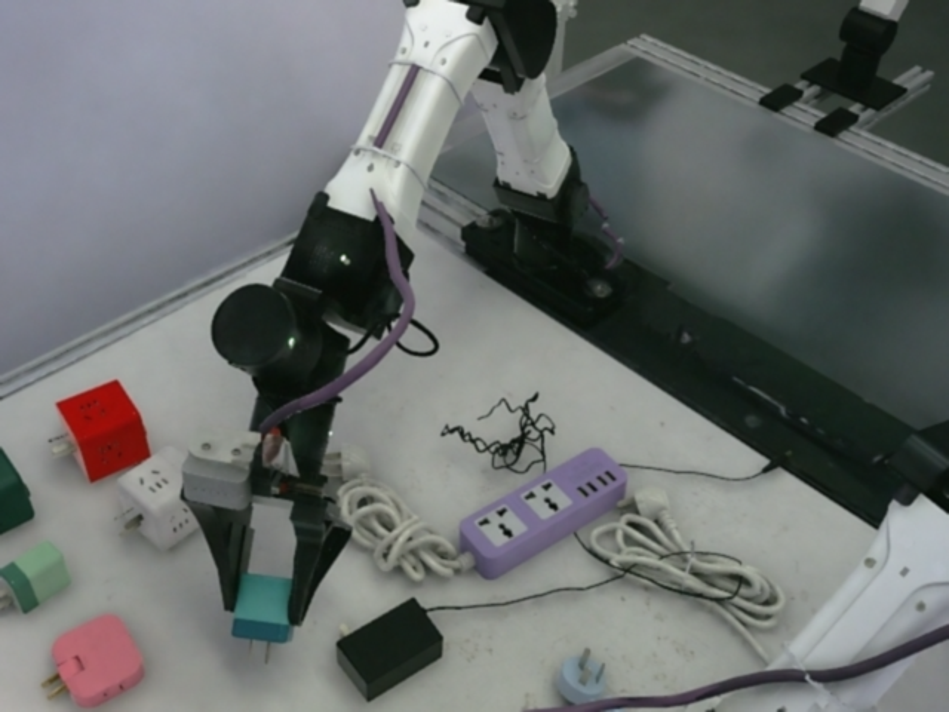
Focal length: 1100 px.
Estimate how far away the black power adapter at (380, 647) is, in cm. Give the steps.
True size ~ 7.7 cm
Opposite edges: (344, 670), (429, 617)
Size in pixels = sqrt((429 - 344)**2 + (670 - 617)**2) = 100 px
Depth = focal length * true size / size in pixels = 1100 * 7.7 / 100 = 84.7 cm
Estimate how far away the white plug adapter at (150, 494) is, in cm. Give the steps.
True size ~ 7.7 cm
Opposite edges: (143, 461), (163, 550)
Size in pixels = sqrt((163 - 143)**2 + (550 - 461)**2) = 91 px
Depth = focal length * true size / size in pixels = 1100 * 7.7 / 91 = 93.1 cm
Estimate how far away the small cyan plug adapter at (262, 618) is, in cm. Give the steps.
True size ~ 4.0 cm
Opposite edges: (234, 613), (288, 623)
Size in pixels = sqrt((288 - 234)**2 + (623 - 613)**2) = 55 px
Depth = focal length * true size / size in pixels = 1100 * 4.0 / 55 = 80.0 cm
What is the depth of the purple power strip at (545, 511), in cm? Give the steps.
True size ~ 17.2 cm
Opposite edges: (458, 561), (622, 468)
Size in pixels = sqrt((622 - 458)**2 + (561 - 468)**2) = 189 px
Depth = focal length * true size / size in pixels = 1100 * 17.2 / 189 = 100.1 cm
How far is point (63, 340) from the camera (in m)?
1.204
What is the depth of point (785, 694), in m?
0.605
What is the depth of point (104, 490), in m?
0.997
